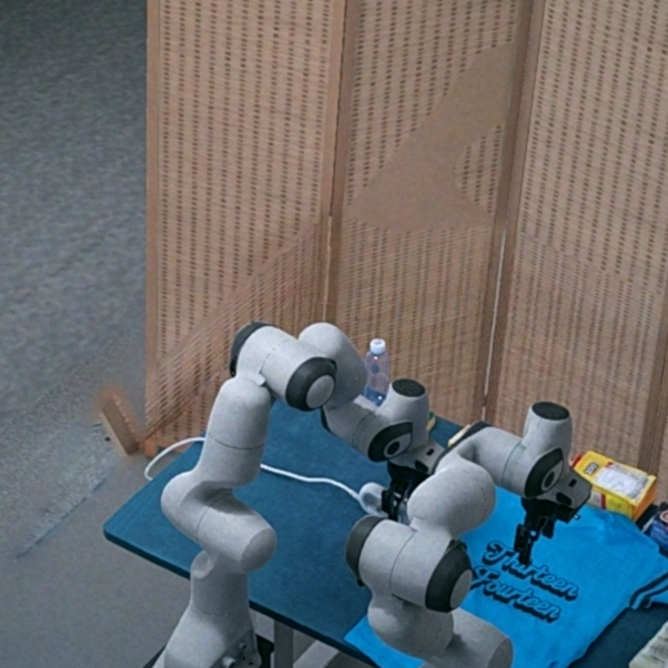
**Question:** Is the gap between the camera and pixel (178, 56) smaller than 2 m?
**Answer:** no

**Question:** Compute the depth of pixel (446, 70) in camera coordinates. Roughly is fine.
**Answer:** 4.8 m

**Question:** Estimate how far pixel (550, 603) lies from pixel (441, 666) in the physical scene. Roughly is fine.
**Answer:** 0.6 m

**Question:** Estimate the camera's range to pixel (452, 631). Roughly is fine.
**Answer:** 3.5 m

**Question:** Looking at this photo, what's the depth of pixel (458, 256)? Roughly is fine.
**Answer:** 5.2 m

